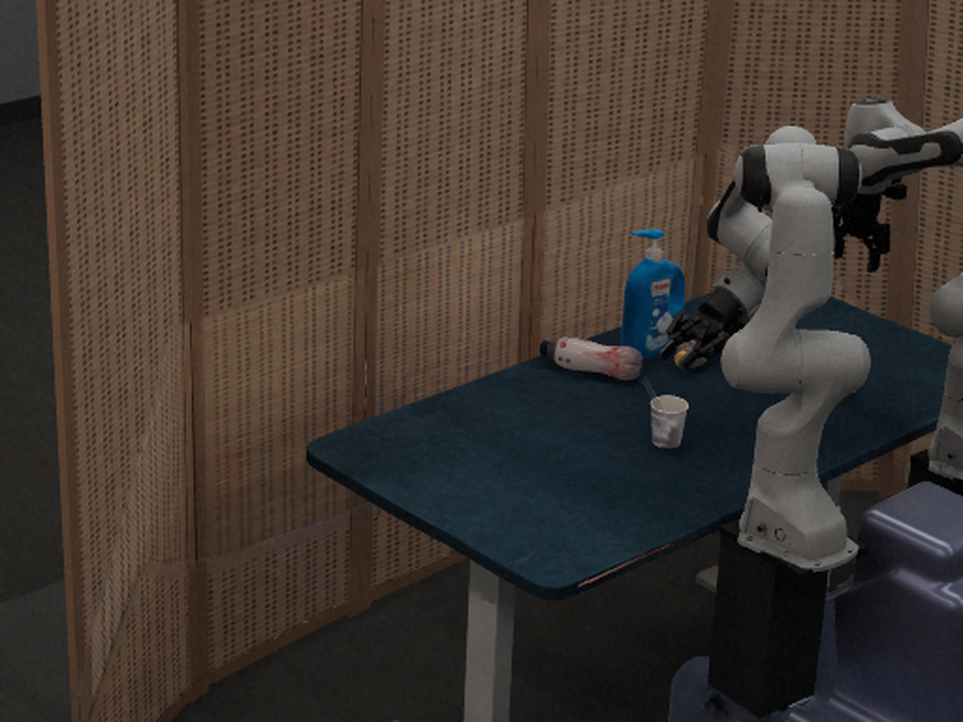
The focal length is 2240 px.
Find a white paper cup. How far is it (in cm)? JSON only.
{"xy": [668, 427], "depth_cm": 429.1}
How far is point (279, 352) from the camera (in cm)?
462.2
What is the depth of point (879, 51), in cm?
522.7
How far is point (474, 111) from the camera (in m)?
4.831
